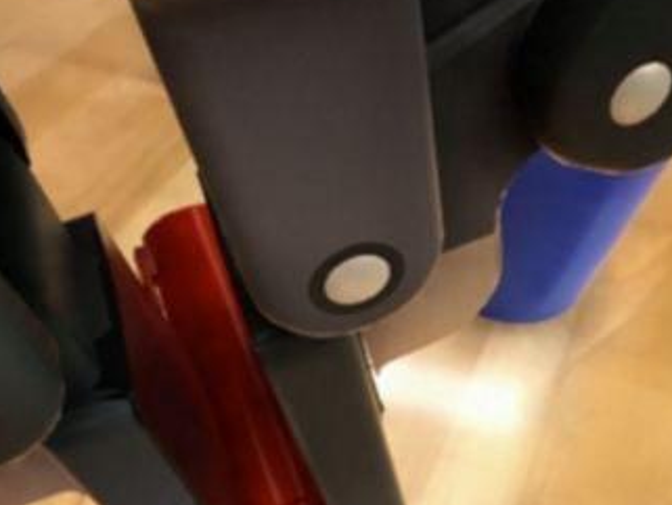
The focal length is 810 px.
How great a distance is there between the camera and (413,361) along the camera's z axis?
262 millimetres

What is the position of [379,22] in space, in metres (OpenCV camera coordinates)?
(0.002, -0.010, 0.036)

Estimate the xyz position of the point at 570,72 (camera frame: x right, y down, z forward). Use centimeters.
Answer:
(1.2, -0.9, 4.2)

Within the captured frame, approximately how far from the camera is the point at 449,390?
0.835ft

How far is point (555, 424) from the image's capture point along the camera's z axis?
0.248 metres

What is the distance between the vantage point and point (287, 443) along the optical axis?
3.24 inches

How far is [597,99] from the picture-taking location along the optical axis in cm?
4.3

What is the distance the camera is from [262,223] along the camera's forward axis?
0.042 meters

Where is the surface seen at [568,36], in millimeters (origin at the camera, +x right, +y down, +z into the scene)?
(12, -11, 41)

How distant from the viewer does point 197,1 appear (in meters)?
0.031

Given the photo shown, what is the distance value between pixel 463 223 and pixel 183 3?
28 mm

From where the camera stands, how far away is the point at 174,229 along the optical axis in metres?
0.090

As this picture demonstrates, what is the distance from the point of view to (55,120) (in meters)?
0.329
